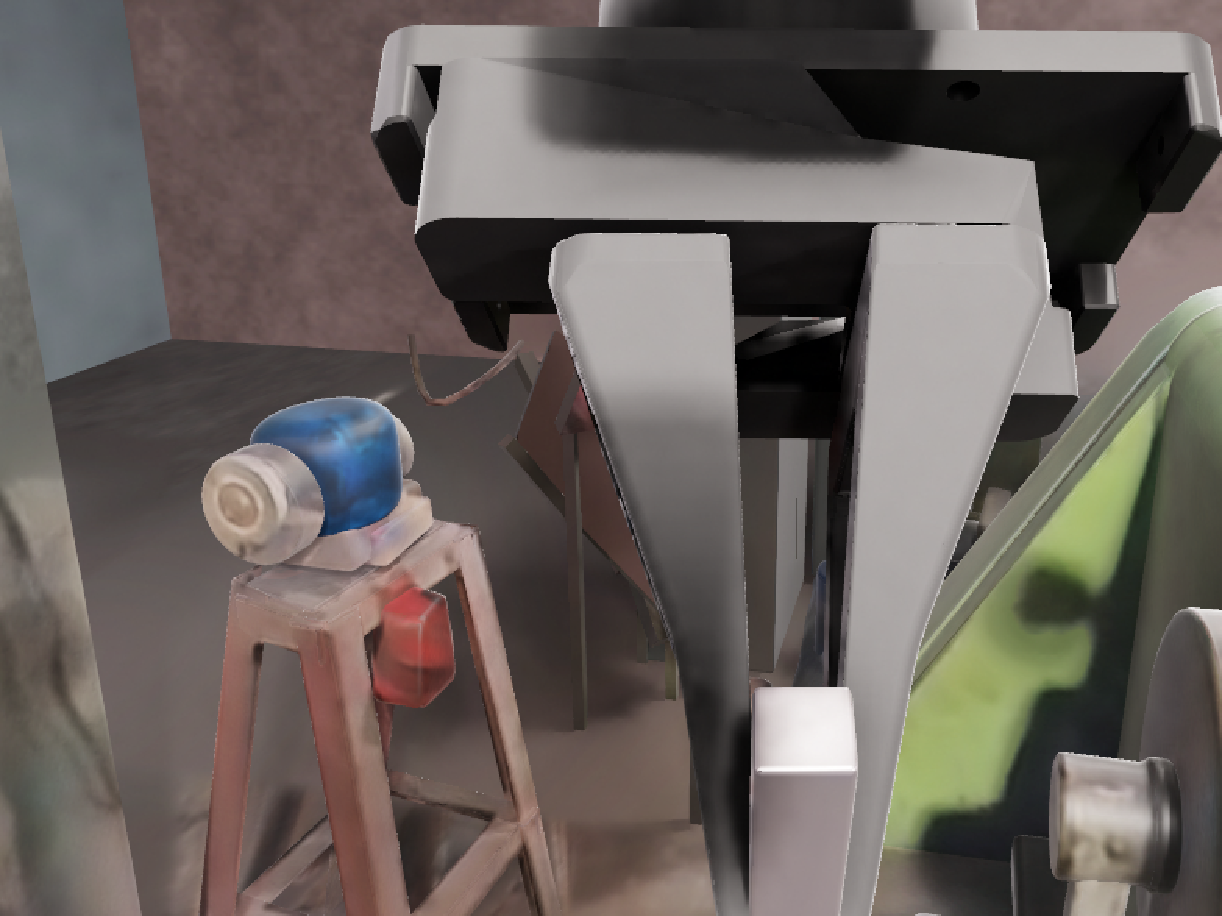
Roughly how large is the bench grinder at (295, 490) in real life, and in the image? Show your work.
Real size ≈ 22.7 cm
Opposite edges: (203, 503), (407, 475)
Size in the image = √((407 - 203)² + (503 - 475)²) = 206 px
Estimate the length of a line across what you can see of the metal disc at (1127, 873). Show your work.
Real size ≈ 4.6 cm
Opposite edges: (1052, 873), (1179, 873)
Size in the image = 1179 - 1052 = 127 px
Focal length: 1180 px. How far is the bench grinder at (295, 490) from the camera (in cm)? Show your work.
Depth = focal length · real size / size in the image = 1180 · 22.7 / 206 = 130.0 cm
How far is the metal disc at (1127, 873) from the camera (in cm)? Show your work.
Depth = focal length · real size / size in the image = 1180 · 4.6 / 127 = 42.7 cm
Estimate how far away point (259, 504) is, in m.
1.25
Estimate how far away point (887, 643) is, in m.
0.13
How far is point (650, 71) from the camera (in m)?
0.14
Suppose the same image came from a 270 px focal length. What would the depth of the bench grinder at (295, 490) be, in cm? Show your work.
Depth = focal length · real size / size in the image = 270 · 22.7 / 206 = 29.8 cm
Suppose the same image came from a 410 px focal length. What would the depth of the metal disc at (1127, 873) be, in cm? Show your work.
Depth = focal length · real size / size in the image = 410 · 4.6 / 127 = 14.9 cm
